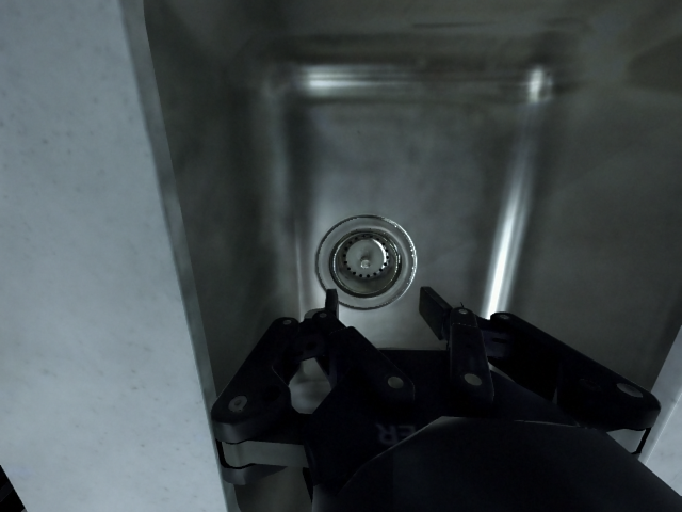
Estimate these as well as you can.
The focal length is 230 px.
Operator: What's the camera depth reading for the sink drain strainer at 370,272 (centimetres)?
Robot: 29.9 cm
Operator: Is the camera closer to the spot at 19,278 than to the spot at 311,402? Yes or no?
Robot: Yes
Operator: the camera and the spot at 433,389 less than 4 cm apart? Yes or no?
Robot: No
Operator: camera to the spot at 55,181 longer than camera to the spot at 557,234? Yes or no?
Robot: No
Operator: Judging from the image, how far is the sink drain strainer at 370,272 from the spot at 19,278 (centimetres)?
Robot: 27.3 cm
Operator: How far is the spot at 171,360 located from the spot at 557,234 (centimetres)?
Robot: 31.4 cm
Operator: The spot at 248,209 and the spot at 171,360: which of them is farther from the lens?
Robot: The spot at 248,209
